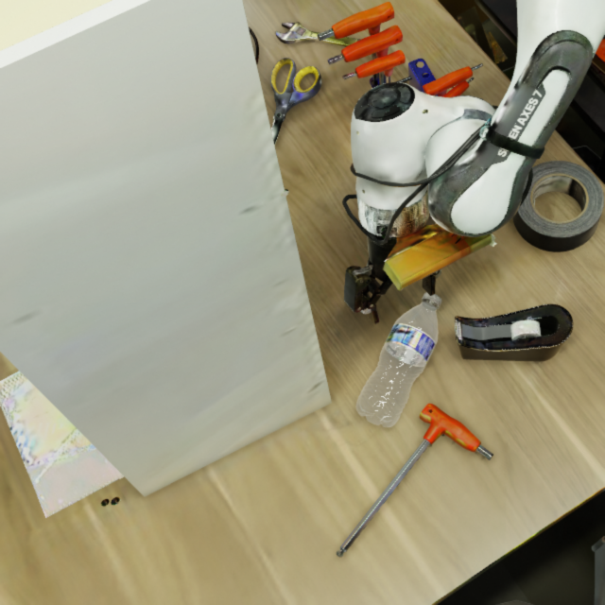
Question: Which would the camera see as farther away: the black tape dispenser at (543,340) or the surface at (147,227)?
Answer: the black tape dispenser at (543,340)

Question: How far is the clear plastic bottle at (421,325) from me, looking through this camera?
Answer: 1.48 m

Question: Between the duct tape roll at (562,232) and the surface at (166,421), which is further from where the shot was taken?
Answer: the duct tape roll at (562,232)

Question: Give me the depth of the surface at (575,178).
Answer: 1.57 m

